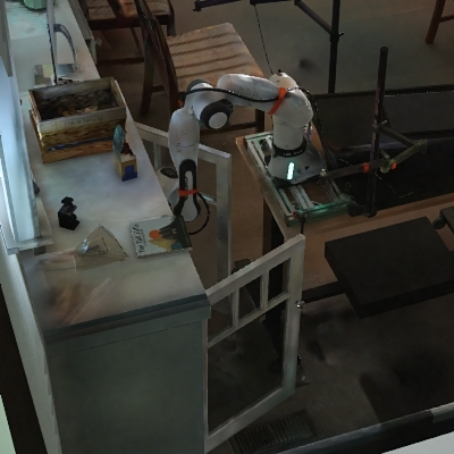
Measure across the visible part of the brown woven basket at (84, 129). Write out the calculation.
Physical size: about 31.4 cm
Edges: (34, 119), (124, 102)
Size in the image = sqrt((124 - 34)^2 + (119 - 102)^2) = 92 px
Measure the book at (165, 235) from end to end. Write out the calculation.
Physical size: about 18.1 cm
Edges: (134, 241), (188, 231)
Size in the image = sqrt((188 - 134)^2 + (241 - 231)^2) = 55 px
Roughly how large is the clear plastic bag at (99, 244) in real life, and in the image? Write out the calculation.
Physical size: about 14.7 cm
Edges: (72, 253), (116, 240)
Size in the image = sqrt((116 - 72)^2 + (253 - 240)^2) = 46 px
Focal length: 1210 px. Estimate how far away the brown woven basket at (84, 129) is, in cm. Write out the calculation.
Depth = focal length * physical size / size in the image = 1210 * 31.4 / 92 = 413.0 cm
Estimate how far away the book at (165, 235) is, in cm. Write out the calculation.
Depth = focal length * physical size / size in the image = 1210 * 18.1 / 55 = 398.2 cm
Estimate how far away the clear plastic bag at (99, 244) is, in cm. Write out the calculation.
Depth = focal length * physical size / size in the image = 1210 * 14.7 / 46 = 386.7 cm
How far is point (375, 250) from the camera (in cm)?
529.5
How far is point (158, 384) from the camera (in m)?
3.988
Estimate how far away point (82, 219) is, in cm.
405.6
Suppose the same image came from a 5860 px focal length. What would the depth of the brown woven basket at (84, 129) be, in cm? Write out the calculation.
Depth = focal length * physical size / size in the image = 5860 * 31.4 / 92 = 2000.0 cm
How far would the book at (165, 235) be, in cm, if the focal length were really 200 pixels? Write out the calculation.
Depth = focal length * physical size / size in the image = 200 * 18.1 / 55 = 65.8 cm
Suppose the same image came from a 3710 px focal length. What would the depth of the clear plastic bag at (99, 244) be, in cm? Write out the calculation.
Depth = focal length * physical size / size in the image = 3710 * 14.7 / 46 = 1185.6 cm
